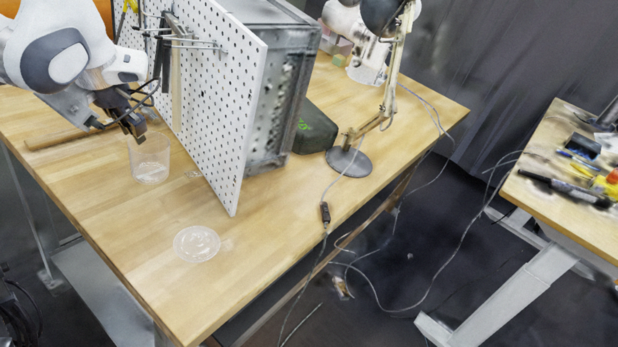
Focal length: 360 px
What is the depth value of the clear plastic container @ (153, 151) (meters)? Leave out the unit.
0.868

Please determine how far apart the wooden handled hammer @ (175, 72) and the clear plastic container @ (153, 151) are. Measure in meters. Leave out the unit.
0.203

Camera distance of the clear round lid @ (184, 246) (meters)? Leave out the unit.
0.713

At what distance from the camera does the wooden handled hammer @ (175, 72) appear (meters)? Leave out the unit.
0.791

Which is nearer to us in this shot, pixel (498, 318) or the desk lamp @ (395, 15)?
desk lamp @ (395, 15)

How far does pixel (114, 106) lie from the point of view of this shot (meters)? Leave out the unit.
0.690

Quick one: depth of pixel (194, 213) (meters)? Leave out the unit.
0.805

